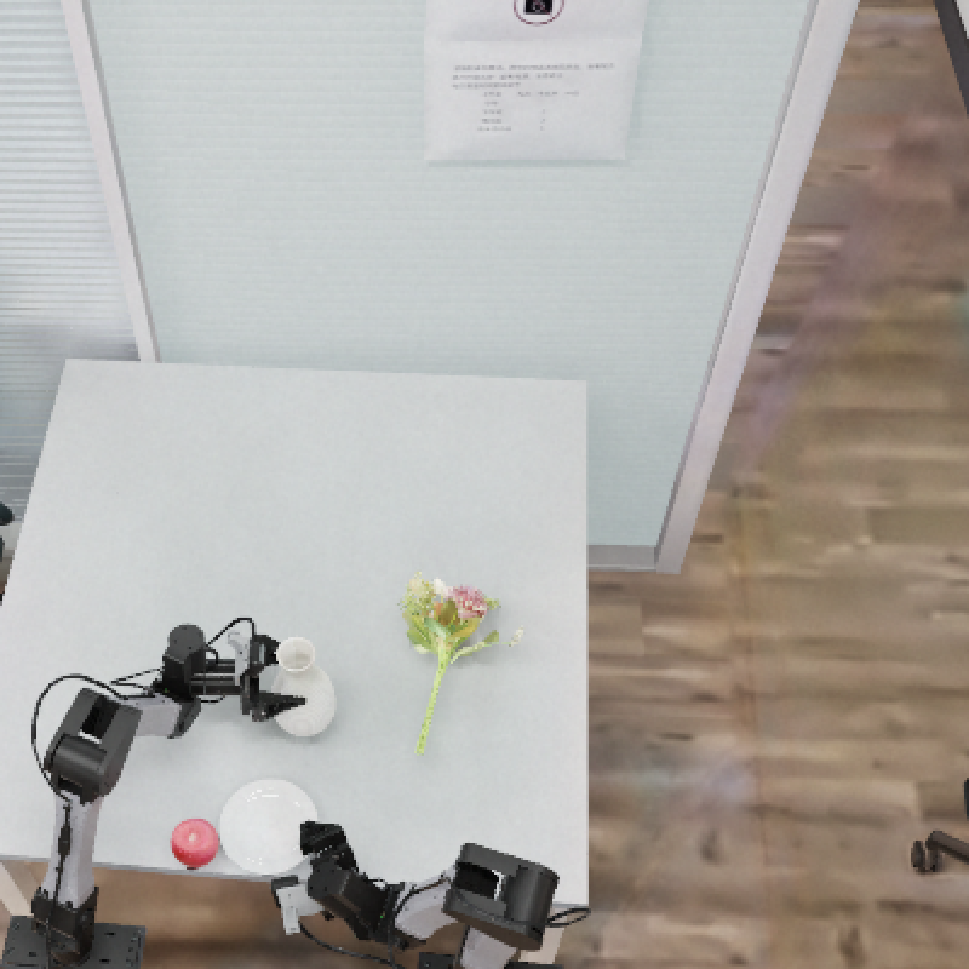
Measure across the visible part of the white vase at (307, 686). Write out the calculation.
Real span ≈ 9.2 cm
Edge pixels: (271, 686), (331, 686)
Apparent span = 331 − 271 = 60 px
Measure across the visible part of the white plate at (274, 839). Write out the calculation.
Real span ≈ 15.0 cm
Edge pixels: (254, 871), (278, 780)
Apparent span = √((278 − 254)² + (871 − 780)²) = 94 px
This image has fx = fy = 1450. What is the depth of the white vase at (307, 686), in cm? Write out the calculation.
Distance from the camera = focal length × real span ÷ apparent span = 1450 × 9.2 ÷ 60 = 222.3 cm
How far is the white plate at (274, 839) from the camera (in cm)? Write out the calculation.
Distance from the camera = focal length × real span ÷ apparent span = 1450 × 15.0 ÷ 94 = 231.4 cm
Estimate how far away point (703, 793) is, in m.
3.034
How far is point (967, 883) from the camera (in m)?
2.893
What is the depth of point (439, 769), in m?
2.306
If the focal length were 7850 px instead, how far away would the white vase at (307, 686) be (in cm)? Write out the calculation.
Distance from the camera = focal length × real span ÷ apparent span = 7850 × 9.2 ÷ 60 = 1203.7 cm
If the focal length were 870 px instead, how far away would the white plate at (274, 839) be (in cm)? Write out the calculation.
Distance from the camera = focal length × real span ÷ apparent span = 870 × 15.0 ÷ 94 = 138.8 cm
